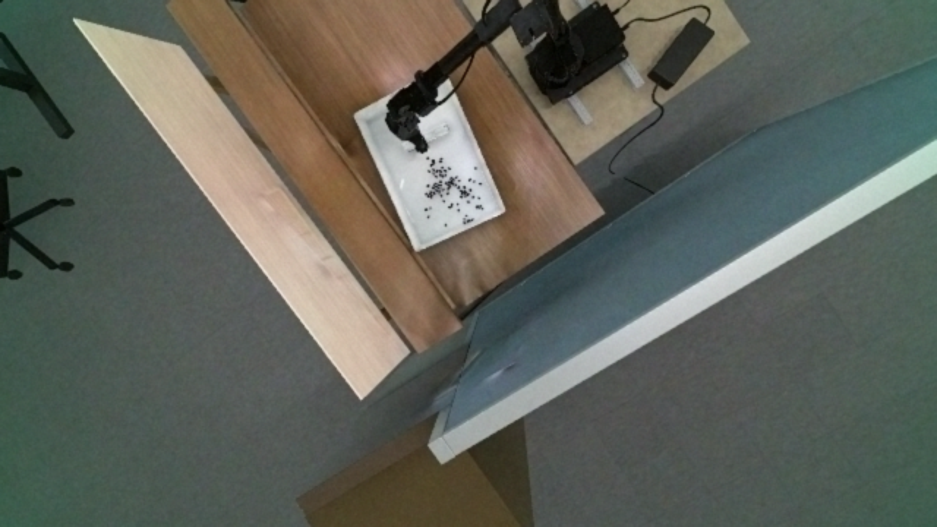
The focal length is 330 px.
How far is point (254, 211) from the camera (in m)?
0.698
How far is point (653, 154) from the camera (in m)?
1.473
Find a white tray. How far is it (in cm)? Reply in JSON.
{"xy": [404, 185], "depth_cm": 85.6}
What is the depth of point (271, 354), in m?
1.796
